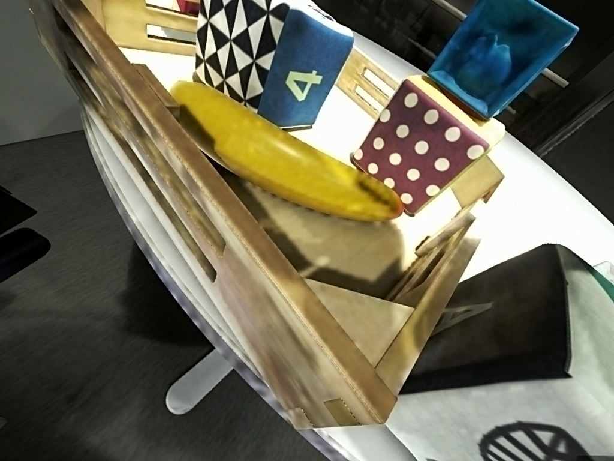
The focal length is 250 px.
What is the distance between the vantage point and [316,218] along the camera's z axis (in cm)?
16.5

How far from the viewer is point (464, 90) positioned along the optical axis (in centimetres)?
16.9

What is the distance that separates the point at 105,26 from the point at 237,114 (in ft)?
0.468

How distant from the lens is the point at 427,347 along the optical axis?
0.342 feet

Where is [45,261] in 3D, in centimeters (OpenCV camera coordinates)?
(-74.8, 8.8, 71.0)

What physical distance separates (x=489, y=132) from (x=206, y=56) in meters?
0.208

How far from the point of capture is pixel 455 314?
4.26 inches

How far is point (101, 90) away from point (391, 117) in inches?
7.05

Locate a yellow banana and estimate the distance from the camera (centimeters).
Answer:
(244, 135), 13.1 centimeters

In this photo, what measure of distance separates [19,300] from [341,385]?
954 mm

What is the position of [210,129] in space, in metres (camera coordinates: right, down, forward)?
(-0.051, -0.054, 0.132)

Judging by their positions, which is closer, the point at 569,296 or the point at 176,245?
the point at 569,296

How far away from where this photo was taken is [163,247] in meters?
0.117

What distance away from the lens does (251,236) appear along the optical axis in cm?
7.4

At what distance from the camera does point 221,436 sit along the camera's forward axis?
0.641 metres

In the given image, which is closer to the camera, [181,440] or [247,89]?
[247,89]

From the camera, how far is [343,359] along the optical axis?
0.206 feet

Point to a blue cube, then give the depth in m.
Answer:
[488,83], 0.159 m

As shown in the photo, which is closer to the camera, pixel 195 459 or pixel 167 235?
pixel 167 235
